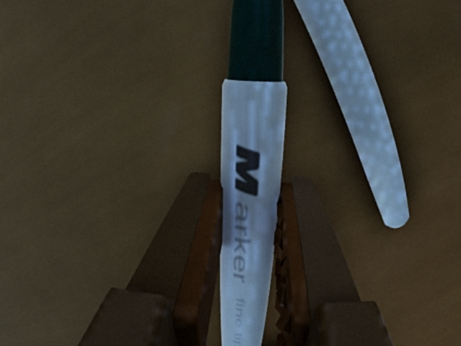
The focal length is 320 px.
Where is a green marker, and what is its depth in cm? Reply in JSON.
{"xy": [247, 184], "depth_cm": 5.8}
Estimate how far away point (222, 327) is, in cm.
7.3
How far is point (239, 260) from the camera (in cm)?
6.3
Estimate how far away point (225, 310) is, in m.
0.070
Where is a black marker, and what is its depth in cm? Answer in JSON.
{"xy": [356, 79], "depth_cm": 7.4}
